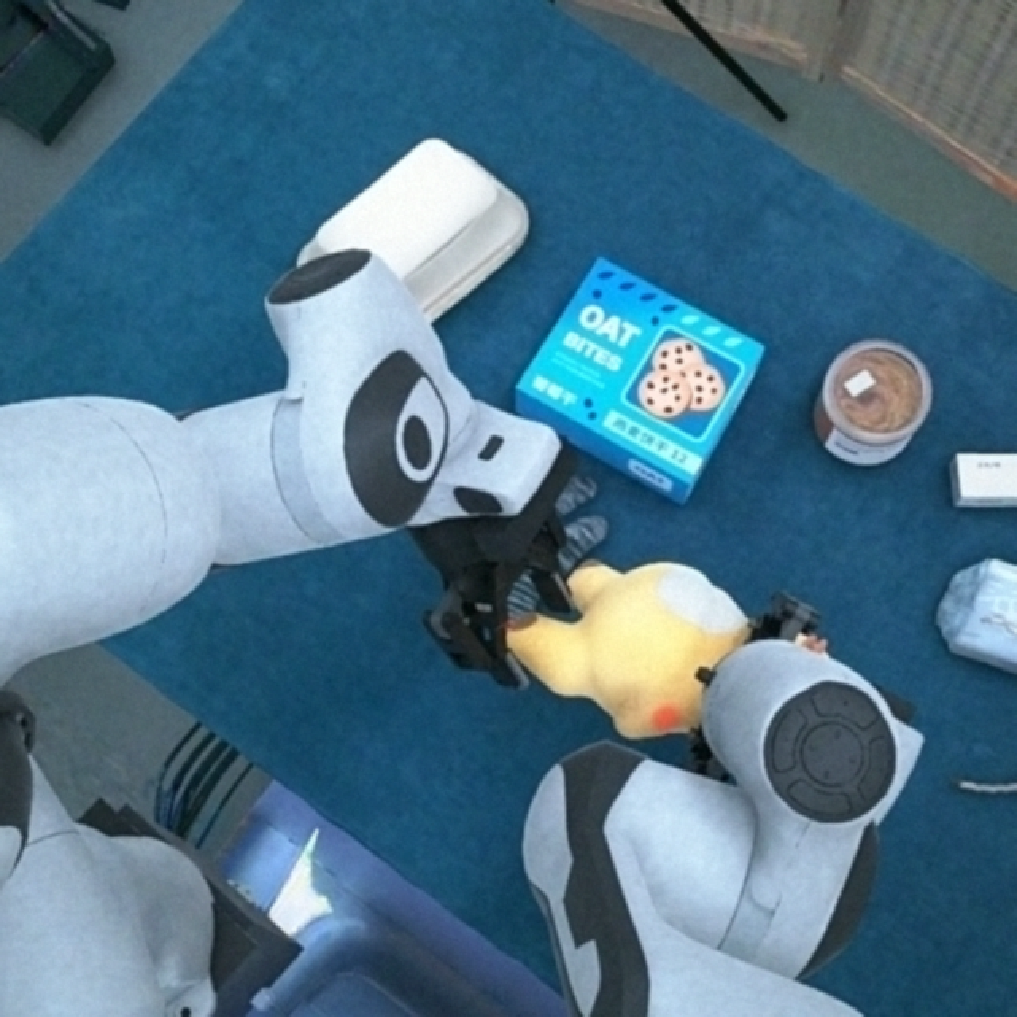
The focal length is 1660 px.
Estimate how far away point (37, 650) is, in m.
0.686
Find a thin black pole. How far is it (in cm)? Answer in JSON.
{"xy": [679, 15], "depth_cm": 224.1}
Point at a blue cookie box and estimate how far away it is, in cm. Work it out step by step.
Pixel: (669, 393)
Edges: (551, 331), (726, 427)
Size in pixels = √((726 - 551)² + (427 - 331)²) = 200 px
Physical size ≈ 16.4 cm
Depth = focal length × physical size / size in pixels = 1660 × 16.4 / 200 = 136.1 cm
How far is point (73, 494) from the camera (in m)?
0.674
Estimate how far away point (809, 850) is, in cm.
85.1
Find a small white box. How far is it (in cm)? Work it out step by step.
Pixel: (979, 480)
Edges: (983, 454), (983, 506)
Size in pixels = 506 - 454 = 52 px
Physical size ≈ 4.3 cm
Depth = focal length × physical size / size in pixels = 1660 × 4.3 / 52 = 137.3 cm
